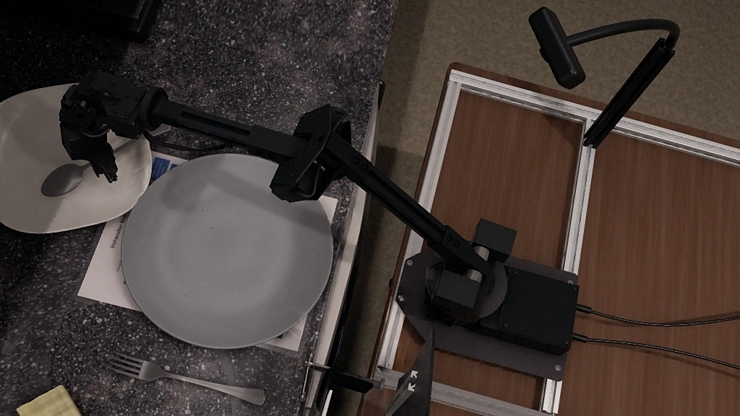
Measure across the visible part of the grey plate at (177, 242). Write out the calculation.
True span ≈ 26.5 cm
Edges: (149, 185), (302, 319)
Span in pixels = sqrt((302 - 149)^2 + (319 - 185)^2) = 203 px
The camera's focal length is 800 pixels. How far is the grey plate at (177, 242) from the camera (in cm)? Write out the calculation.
Depth = focal length * true span / span in pixels = 800 * 26.5 / 203 = 104.4 cm
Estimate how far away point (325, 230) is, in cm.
104.2
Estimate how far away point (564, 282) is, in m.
1.031
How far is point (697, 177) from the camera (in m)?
1.198
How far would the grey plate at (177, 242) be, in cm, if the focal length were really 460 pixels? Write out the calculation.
Depth = focal length * true span / span in pixels = 460 * 26.5 / 203 = 60.0 cm
